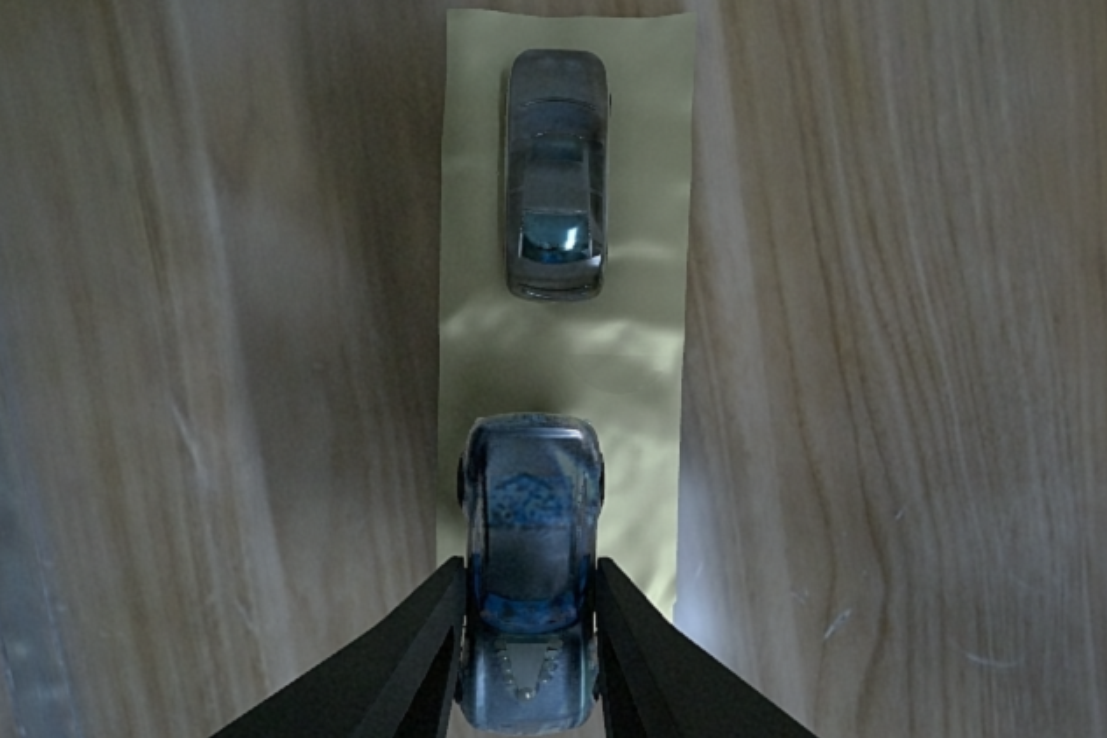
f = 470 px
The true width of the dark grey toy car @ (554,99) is 2.9 cm.
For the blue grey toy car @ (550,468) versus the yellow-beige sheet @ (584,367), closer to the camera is the blue grey toy car.
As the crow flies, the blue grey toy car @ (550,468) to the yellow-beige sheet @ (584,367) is 6.2 cm.
